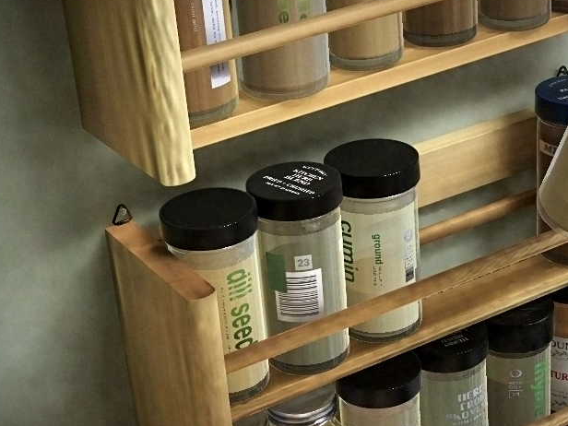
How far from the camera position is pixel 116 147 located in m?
0.629

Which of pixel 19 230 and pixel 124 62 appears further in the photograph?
pixel 19 230

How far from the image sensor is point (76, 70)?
0.645 m

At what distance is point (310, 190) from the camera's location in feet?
2.190

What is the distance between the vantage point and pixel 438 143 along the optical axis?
776 mm

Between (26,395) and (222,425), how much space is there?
120 mm

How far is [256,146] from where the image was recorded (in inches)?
28.37

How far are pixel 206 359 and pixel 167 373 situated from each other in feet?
0.159

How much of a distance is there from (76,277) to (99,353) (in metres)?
0.050

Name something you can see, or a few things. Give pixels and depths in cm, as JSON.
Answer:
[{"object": "wooden spice shelf", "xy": [155, 351], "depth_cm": 67.5}]

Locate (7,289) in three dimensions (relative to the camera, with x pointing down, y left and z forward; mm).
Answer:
(39, 142, 672)

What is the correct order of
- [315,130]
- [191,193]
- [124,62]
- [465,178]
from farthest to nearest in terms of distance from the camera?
[465,178]
[315,130]
[191,193]
[124,62]

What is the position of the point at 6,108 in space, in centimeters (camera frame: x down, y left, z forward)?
(-5.1, 13.5, 63.9)

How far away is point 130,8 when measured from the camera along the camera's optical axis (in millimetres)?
563

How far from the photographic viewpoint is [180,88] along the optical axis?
57.3cm

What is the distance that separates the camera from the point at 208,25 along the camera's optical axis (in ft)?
1.973

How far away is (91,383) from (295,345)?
0.413 ft
